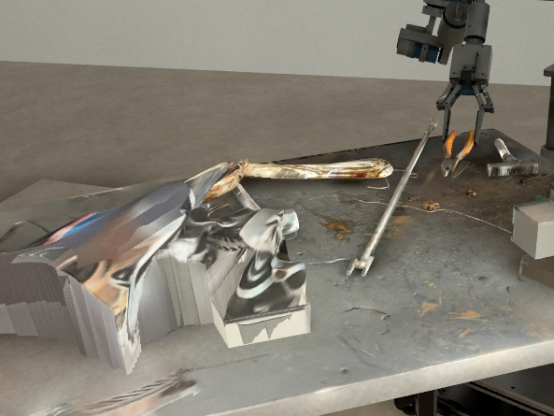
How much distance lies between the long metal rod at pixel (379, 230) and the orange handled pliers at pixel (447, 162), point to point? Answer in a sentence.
A string stretched from the long metal rod at pixel (379, 230) to the orange handled pliers at pixel (447, 162) would measure 0.27m.
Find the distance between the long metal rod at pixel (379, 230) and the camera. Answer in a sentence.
The long metal rod at pixel (379, 230) appears at a camera distance of 1.31m.
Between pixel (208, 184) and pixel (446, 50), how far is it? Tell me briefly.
A string stretched from pixel (446, 50) to pixel (208, 184) would measure 1.00m.
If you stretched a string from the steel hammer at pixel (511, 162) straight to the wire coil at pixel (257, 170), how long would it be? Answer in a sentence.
From the steel hammer at pixel (511, 162) to the wire coil at pixel (257, 170) it is 0.53m.
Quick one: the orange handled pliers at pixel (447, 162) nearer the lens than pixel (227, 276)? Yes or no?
No
